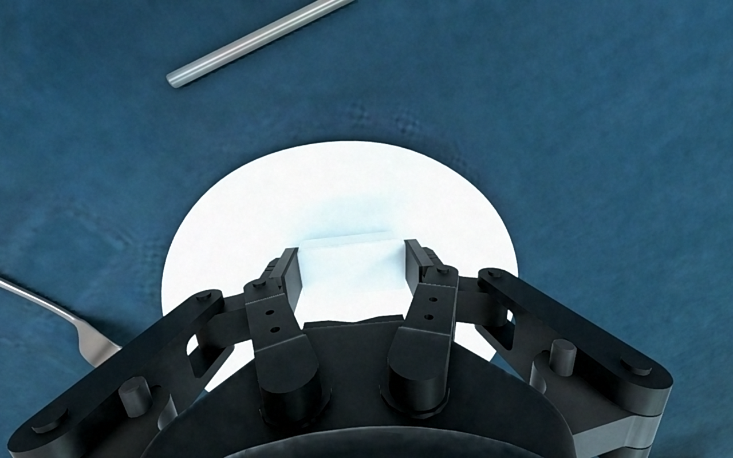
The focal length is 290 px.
distance from the thin stick at (x=216, y=58) to the white eraser block at (x=327, y=275) (centimetres): 11.3
the silver fork at (x=89, y=344)–point (x=19, y=160) distance (centimetres): 10.6
Euclidean point (x=718, y=209)–point (x=364, y=271) (centimetres): 23.8
depth to the white eraser block at (x=327, y=275) (centimetres): 15.1
distance from camera to the silver fork at (x=89, y=344) (centimetres): 16.8
point (x=348, y=257) camera distance (centimetres): 14.8
d(point (x=709, y=111), point (x=462, y=67)) (centimetres): 14.9
